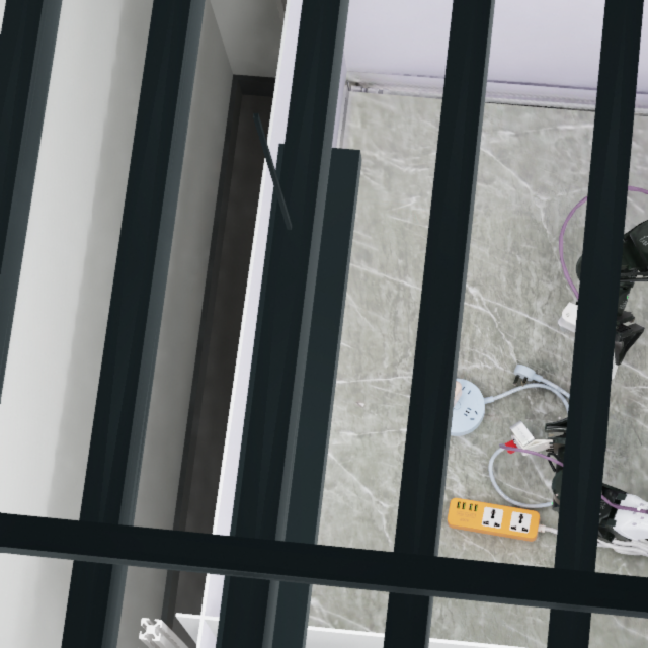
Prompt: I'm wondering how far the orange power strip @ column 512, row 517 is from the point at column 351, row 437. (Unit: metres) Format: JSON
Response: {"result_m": 0.33}

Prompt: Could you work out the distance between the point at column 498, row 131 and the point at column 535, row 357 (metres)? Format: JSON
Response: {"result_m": 0.44}

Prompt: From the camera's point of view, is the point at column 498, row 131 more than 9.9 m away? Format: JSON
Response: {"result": false}

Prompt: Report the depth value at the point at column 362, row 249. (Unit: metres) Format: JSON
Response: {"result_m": 4.40}

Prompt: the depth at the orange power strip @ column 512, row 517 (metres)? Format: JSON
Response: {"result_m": 4.21}

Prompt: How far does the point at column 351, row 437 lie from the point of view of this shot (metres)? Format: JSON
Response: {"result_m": 4.31}

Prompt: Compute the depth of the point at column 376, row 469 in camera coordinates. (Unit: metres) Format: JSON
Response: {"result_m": 4.29}

